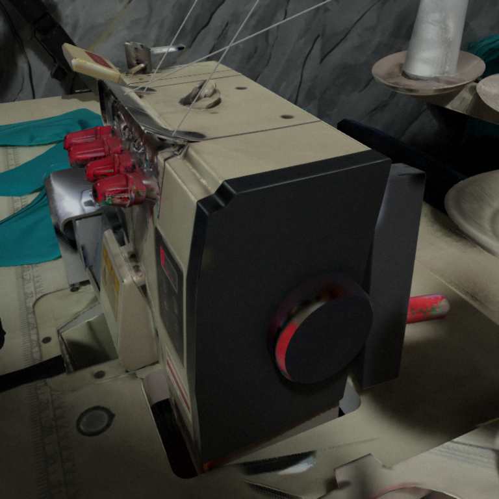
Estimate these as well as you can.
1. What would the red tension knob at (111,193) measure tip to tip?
3.3 cm
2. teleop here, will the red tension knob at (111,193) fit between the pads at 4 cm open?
yes
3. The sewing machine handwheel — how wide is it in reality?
6.9 cm
